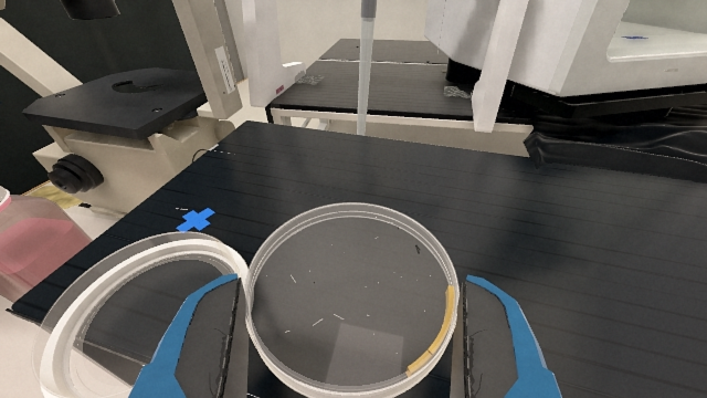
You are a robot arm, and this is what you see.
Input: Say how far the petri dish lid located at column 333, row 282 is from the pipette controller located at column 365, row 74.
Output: 24.6 cm
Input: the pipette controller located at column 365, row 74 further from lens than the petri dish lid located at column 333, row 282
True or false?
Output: True
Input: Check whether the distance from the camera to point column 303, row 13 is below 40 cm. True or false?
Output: False
